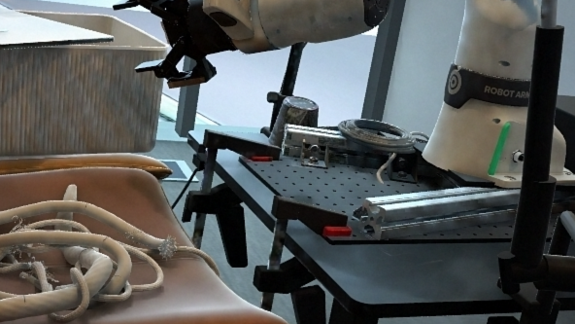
<question>Estimate the camera's range to the frayed white cord at pixel (78, 276). In centimetres, please.</question>
<answer>Depth: 81 cm.</answer>
<question>Give me the range from the camera to the white rope at pixel (113, 284). In centimetres, please.</question>
<answer>Close to 88 cm.</answer>
<question>How far is the spot at (363, 28) located from the spot at (562, 123), in centimetres?</question>
<answer>Estimated: 63 cm.</answer>
<question>Between the spot at (562, 123) and the long white cord at pixel (134, 250), what's closest to the camera?</question>
<answer>The long white cord at pixel (134, 250) is in front.</answer>
<question>How far would I have to move to get from the spot at (90, 46) to the frayed white cord at pixel (78, 276) in a straight line, in centimetres?</question>
<answer>Best guess: 48 cm.</answer>
<question>Measure how far the white rope at pixel (113, 284) and the long white cord at pixel (134, 250) are from each other. In centimetres, please.</question>
<answer>Straight line: 8 cm.</answer>
